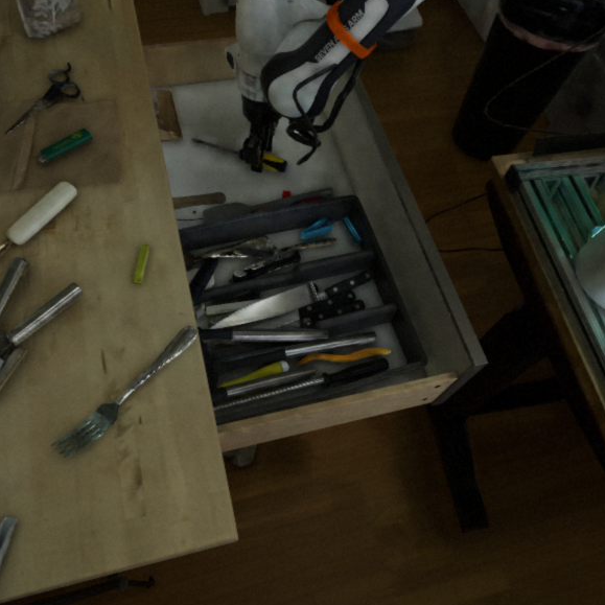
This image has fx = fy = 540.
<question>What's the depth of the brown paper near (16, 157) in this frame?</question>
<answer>30.4 in</answer>
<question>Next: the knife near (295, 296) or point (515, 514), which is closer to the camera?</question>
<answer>The knife near (295, 296)</answer>
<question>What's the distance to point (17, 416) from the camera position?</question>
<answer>23.8 in</answer>
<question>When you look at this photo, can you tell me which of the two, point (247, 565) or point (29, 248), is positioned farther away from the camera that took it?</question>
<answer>Point (247, 565)</answer>
